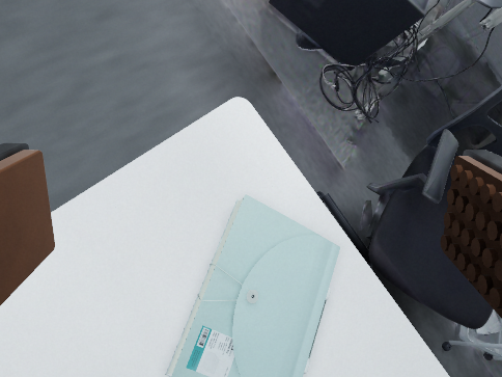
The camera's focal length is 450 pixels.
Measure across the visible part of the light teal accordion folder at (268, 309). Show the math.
Actual span ≈ 24.4 cm
Opposite edges: (202, 283), (318, 329)
Apparent span = √((318 − 202)² + (329 − 283)²) = 125 px
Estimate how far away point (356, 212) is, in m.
2.011
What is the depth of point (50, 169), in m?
1.474
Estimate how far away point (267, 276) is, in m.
0.833
